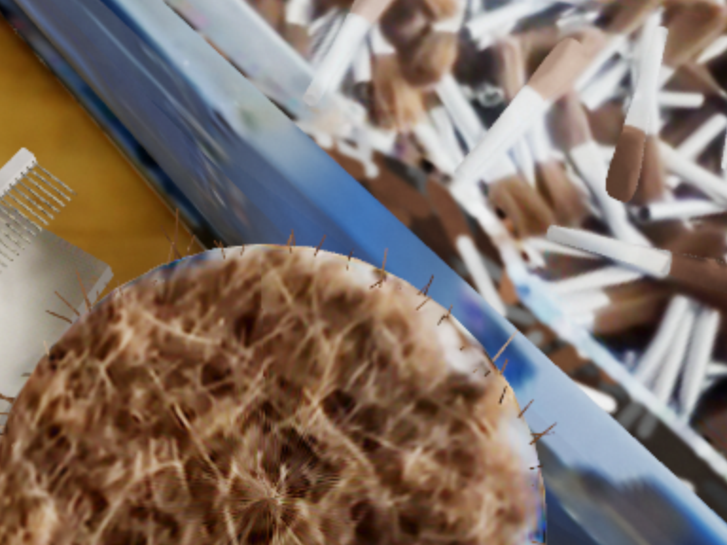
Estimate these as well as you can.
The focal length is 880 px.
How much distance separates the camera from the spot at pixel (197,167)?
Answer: 28.6 cm
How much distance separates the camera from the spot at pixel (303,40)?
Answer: 24.3 cm
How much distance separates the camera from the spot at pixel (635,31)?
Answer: 28.0 cm
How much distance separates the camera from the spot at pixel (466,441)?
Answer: 13.6 cm
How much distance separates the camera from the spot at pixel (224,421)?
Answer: 13.2 cm
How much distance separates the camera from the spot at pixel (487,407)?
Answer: 13.8 cm
